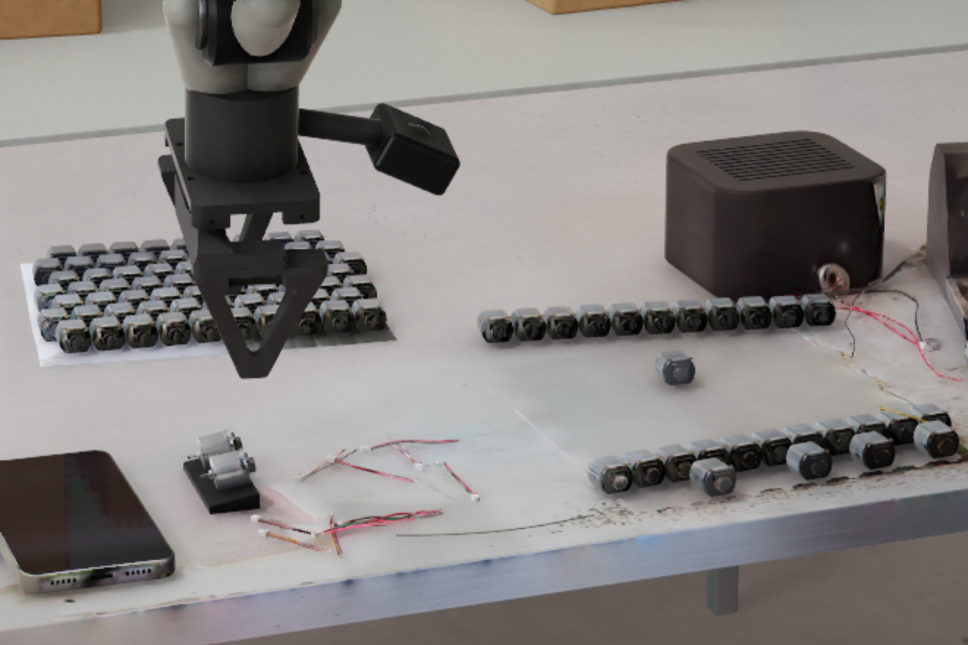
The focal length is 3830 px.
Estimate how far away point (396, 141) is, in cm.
192.8
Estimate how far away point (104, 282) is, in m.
2.333
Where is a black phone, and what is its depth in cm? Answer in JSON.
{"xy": [97, 544], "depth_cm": 196.0}
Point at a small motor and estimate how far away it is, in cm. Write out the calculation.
Position in the image: (866, 444)
Edges: (849, 450), (894, 450)
Size in the image = 894 - 849 = 45 px
True size ≈ 2.5 cm
Depth = focal length * true size / size in the image = 3830 * 2.5 / 45 = 212.8 cm
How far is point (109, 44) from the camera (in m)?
2.902
